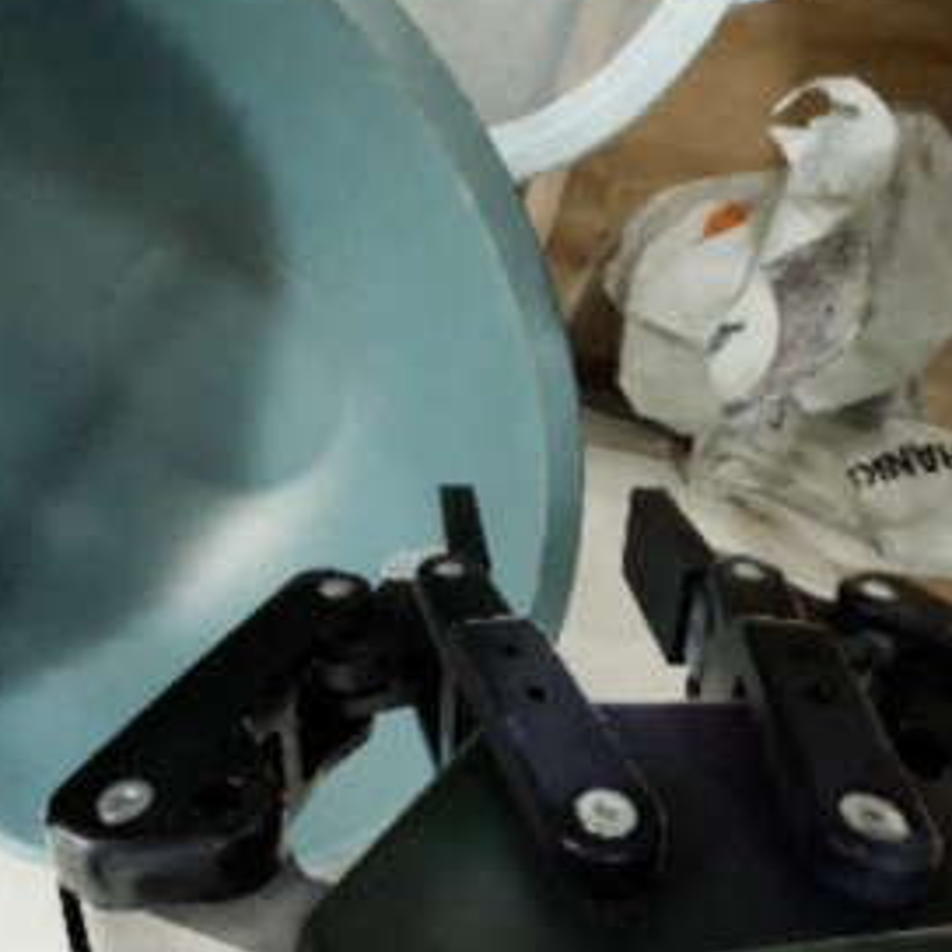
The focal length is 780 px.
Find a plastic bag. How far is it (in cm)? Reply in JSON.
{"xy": [715, 302], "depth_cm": 63.9}
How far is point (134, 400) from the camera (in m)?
0.332
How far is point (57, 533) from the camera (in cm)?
33.4
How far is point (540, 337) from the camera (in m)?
0.162
